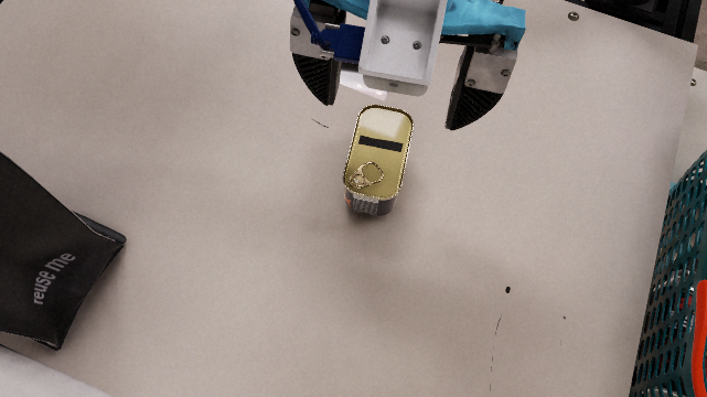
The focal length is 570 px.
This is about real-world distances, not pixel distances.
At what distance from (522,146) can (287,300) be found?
0.29 meters

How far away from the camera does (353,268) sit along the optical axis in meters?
0.55

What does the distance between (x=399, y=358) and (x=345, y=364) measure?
0.160 ft

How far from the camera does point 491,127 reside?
0.61 meters

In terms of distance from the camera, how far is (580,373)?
20.16 inches

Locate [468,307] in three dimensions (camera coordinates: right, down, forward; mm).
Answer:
(108, 102, 534)

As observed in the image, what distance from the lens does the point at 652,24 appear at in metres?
0.69

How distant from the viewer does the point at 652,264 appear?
55.6cm

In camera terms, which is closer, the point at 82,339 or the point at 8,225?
the point at 8,225

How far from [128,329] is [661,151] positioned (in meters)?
0.57

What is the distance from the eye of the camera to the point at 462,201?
578 mm

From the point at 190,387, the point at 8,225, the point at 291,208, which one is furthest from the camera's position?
the point at 291,208

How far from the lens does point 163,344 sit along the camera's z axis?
514mm

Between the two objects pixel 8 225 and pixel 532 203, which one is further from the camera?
pixel 532 203

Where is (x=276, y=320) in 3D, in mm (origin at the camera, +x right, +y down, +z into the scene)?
(-71, 112, 525)

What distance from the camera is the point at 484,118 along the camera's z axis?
24.35 inches

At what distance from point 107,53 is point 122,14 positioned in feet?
0.18

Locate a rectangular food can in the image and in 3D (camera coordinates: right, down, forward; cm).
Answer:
[379,130], at (2.6, -6.6, 55.4)
